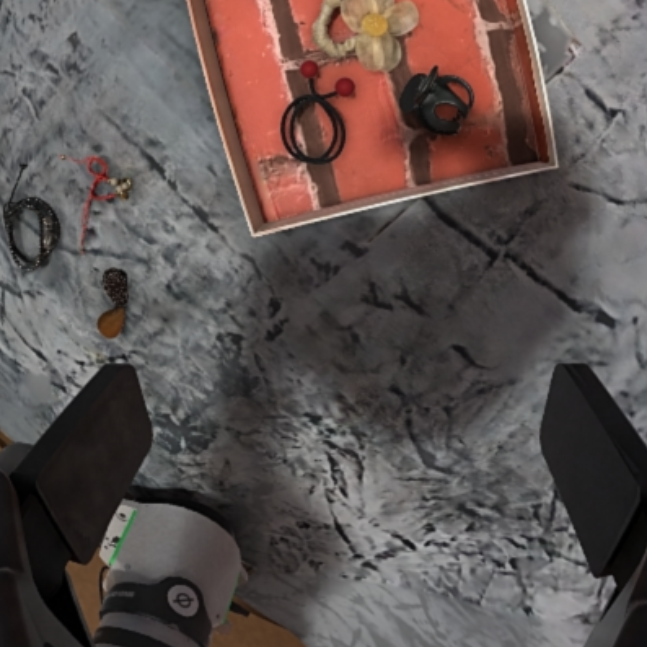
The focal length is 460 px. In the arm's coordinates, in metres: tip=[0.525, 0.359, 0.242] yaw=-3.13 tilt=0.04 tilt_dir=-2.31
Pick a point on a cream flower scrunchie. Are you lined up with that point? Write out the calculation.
Cream flower scrunchie: at (370, 17)
Where the gripper would land: (356, 193)
Gap right in the image: about 0.012 m
Gap up in the image: about 0.138 m
Image right, in the arm's axes = (cos(yaw), sin(yaw)) = (cos(-3.13), sin(-3.13)) = (-1.000, -0.012)
Image up, in the arm's axes = (-sin(yaw), cos(yaw)) = (0.012, -1.000)
Move = gap right * image right + gap up * image up = 0.012 * (-1.000, -0.012) + 0.138 * (0.012, -1.000) = (-0.010, -0.138) m
Target = tip + move = (0.525, 0.359) + (-0.010, -0.138) = (0.515, 0.221) m
Distance to move = sqrt((-0.010)^2 + (-0.138)^2) = 0.138 m
Lined up (within 0.02 m)? 0.138 >= 0.02, so no
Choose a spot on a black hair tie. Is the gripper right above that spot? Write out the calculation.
Black hair tie: at (310, 74)
Where the gripper would land: (356, 193)
Gap right in the image: about -0.033 m
Gap up in the image: about 0.095 m
Image right, in the arm's axes = (cos(yaw), sin(yaw)) = (cos(-3.13), sin(-3.13)) = (-1.000, -0.012)
Image up, in the arm's axes = (-sin(yaw), cos(yaw)) = (0.012, -1.000)
Move = gap right * image right + gap up * image up = -0.033 * (-1.000, -0.012) + 0.095 * (0.012, -1.000) = (0.034, -0.095) m
Target = tip + move = (0.525, 0.359) + (0.034, -0.095) = (0.559, 0.264) m
Distance to move = sqrt(0.034^2 + (-0.095)^2) = 0.101 m
Lined up (within 0.02 m)? 0.101 >= 0.02, so no
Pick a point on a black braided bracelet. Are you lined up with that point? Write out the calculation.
Black braided bracelet: at (44, 238)
Where the gripper would land: (356, 193)
Gap right in the image: about -0.290 m
Gap up in the image: about -0.022 m
Image right, in the arm's axes = (cos(yaw), sin(yaw)) = (cos(-3.13), sin(-3.13)) = (-1.000, -0.012)
Image up, in the arm's axes = (-sin(yaw), cos(yaw)) = (0.012, -1.000)
Move = gap right * image right + gap up * image up = -0.290 * (-1.000, -0.012) + (-0.022) * (0.012, -1.000) = (0.290, 0.025) m
Target = tip + move = (0.525, 0.359) + (0.290, 0.025) = (0.815, 0.384) m
Distance to move = sqrt(0.290^2 + 0.025^2) = 0.291 m
Lined up (within 0.02 m)? 0.291 >= 0.02, so no
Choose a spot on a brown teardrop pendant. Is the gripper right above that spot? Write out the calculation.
Brown teardrop pendant: at (111, 323)
Where the gripper would land: (356, 193)
Gap right in the image: about -0.234 m
Gap up in the image: about -0.110 m
Image right, in the arm's axes = (cos(yaw), sin(yaw)) = (cos(-3.13), sin(-3.13)) = (-1.000, -0.012)
Image up, in the arm's axes = (-sin(yaw), cos(yaw)) = (0.012, -1.000)
Move = gap right * image right + gap up * image up = -0.234 * (-1.000, -0.012) + (-0.110) * (0.012, -1.000) = (0.233, 0.113) m
Target = tip + move = (0.525, 0.359) + (0.233, 0.113) = (0.758, 0.472) m
Distance to move = sqrt(0.233^2 + 0.113^2) = 0.259 m
Lined up (within 0.02 m)? 0.259 >= 0.02, so no
